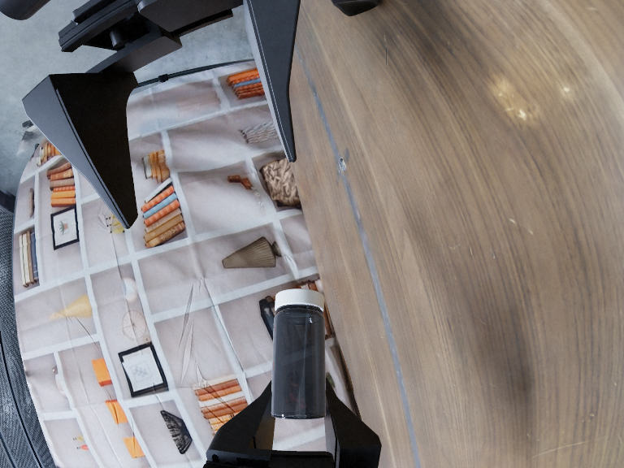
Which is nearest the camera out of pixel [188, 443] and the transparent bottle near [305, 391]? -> The transparent bottle near [305, 391].
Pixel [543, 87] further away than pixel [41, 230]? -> No.
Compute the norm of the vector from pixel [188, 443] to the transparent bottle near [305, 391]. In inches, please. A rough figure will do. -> 22 inches.
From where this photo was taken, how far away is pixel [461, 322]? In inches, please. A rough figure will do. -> 9 inches.
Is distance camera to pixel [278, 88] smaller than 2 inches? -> No.
